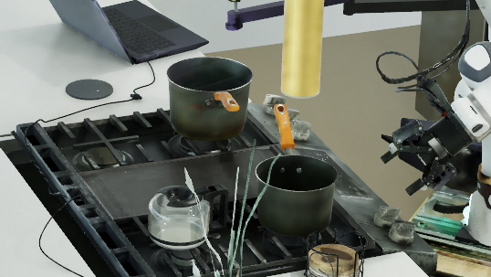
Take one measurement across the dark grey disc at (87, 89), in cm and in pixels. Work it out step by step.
Real size ≈ 11.0 cm
Edges: (65, 89), (112, 89)
Size in pixels = 112 - 65 = 47 px
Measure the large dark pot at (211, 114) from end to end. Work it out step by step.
Real size ≈ 17.3 cm
Edges: (169, 98), (248, 98)
Size in pixels = 248 - 169 = 79 px
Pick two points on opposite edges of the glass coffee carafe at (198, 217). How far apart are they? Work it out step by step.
Real size ≈ 16.6 cm
Edges: (148, 219), (227, 216)
Size in pixels = √((227 - 148)² + (219 - 216)²) = 79 px
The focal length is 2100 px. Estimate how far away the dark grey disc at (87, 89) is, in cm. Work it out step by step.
Depth = focal length × real size / size in pixels = 2100 × 11.0 / 47 = 491.5 cm
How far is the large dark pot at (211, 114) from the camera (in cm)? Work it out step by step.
Depth = focal length × real size / size in pixels = 2100 × 17.3 / 79 = 459.9 cm
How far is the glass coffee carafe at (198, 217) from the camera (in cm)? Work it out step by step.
Depth = focal length × real size / size in pixels = 2100 × 16.6 / 79 = 441.3 cm
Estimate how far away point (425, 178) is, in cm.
413.0
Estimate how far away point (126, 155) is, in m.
4.656
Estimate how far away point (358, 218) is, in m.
4.383
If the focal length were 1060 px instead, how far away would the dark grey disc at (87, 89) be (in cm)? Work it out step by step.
Depth = focal length × real size / size in pixels = 1060 × 11.0 / 47 = 248.1 cm
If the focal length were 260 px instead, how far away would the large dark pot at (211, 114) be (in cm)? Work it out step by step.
Depth = focal length × real size / size in pixels = 260 × 17.3 / 79 = 56.9 cm
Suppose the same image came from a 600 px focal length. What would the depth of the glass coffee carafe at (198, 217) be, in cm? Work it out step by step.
Depth = focal length × real size / size in pixels = 600 × 16.6 / 79 = 126.1 cm
